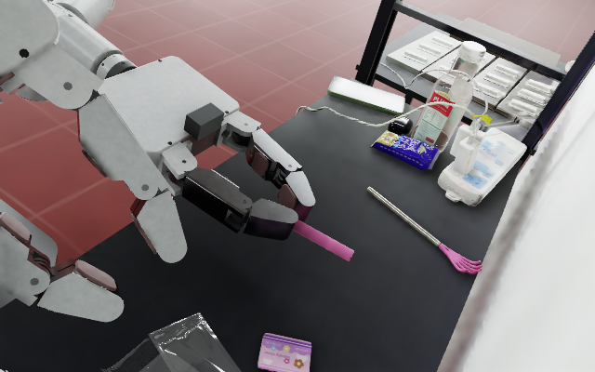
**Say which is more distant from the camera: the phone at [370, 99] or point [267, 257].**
The phone at [370, 99].

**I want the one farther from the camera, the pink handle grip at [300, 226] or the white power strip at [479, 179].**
The white power strip.

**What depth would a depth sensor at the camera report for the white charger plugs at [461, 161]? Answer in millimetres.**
About 742 millimetres.

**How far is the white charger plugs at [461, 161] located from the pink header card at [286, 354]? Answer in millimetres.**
About 443 millimetres.

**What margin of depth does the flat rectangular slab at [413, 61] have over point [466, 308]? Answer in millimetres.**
About 268 millimetres.

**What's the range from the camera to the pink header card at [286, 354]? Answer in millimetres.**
About 483 millimetres.

